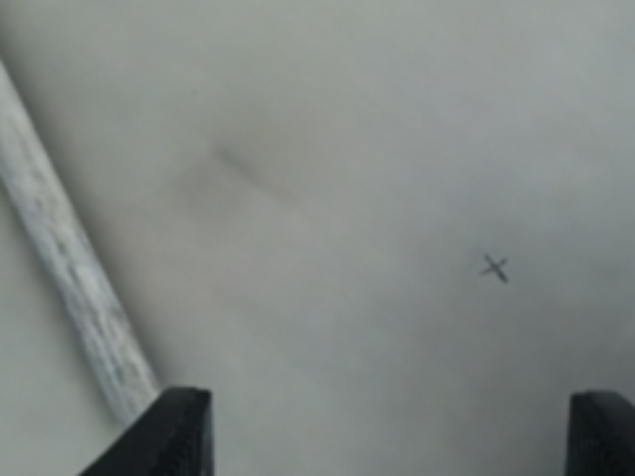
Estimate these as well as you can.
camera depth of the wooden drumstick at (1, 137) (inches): 9.4
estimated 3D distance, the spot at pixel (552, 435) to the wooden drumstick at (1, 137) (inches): 7.1
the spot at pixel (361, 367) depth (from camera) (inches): 9.7
